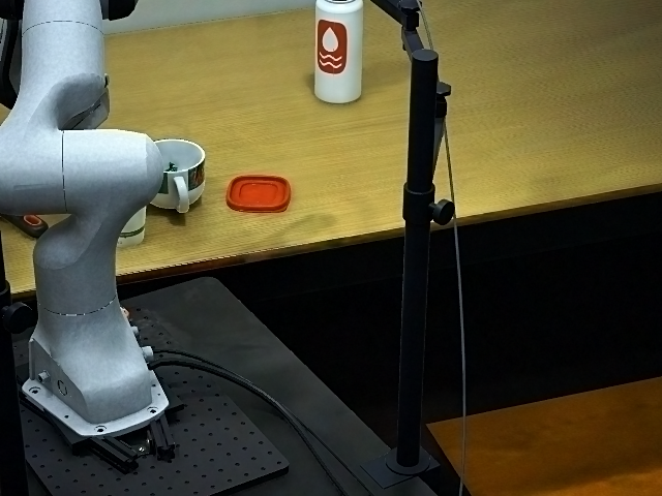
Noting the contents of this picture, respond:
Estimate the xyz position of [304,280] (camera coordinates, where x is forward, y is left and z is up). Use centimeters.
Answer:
(412.1, 6.3, -7.7)

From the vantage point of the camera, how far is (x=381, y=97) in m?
3.406

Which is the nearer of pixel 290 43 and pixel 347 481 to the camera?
pixel 347 481

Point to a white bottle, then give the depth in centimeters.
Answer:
(335, 78), 334.6 centimeters

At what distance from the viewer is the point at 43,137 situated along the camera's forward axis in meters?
2.259

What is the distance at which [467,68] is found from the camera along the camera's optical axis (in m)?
3.515

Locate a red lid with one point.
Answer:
[256, 199]

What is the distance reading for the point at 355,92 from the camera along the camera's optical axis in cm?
337.8

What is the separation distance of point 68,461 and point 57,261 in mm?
272

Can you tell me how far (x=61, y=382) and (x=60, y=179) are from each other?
0.310m

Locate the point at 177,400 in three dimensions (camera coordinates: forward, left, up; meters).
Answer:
(2.419, 0.214, -0.213)

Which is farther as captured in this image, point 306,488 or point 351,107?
point 351,107

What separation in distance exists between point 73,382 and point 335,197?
85.3 centimetres

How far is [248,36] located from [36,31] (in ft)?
4.433

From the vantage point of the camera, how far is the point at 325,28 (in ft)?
10.831

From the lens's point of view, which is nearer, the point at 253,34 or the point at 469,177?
the point at 469,177

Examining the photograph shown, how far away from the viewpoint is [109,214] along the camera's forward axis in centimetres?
227.9

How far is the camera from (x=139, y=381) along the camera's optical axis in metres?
2.376

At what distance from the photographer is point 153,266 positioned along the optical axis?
2889 millimetres
